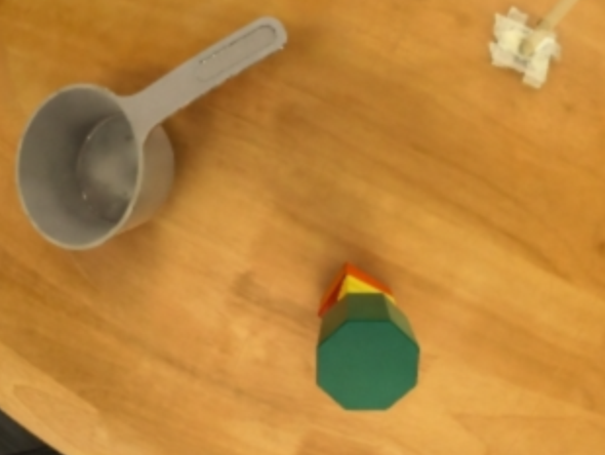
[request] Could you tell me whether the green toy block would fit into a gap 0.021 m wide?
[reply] No.
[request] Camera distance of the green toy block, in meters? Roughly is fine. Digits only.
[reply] 0.15
